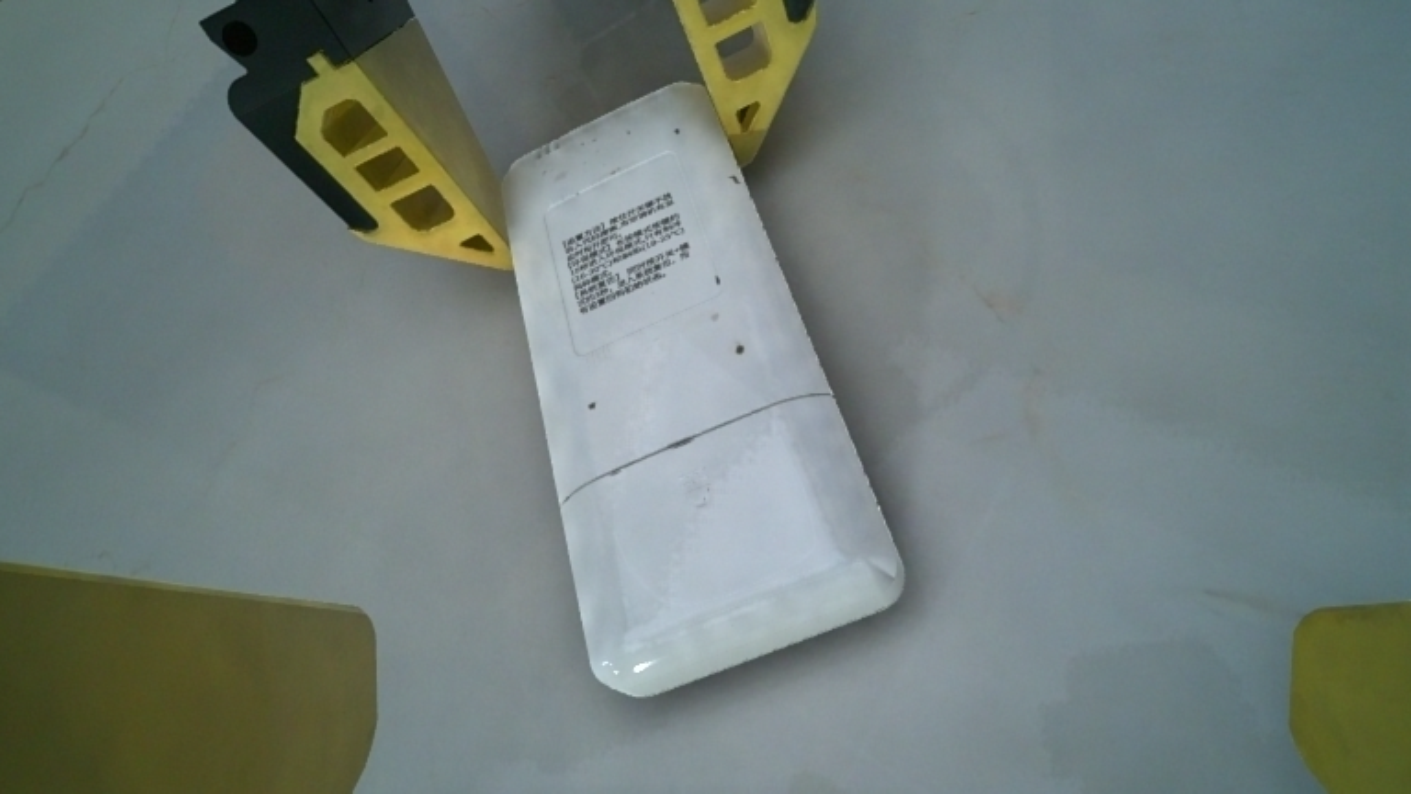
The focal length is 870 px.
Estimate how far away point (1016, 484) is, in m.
0.15
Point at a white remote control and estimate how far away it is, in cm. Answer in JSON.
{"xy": [627, 326], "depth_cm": 16.9}
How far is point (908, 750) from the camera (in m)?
0.14
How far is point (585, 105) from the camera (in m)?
0.24
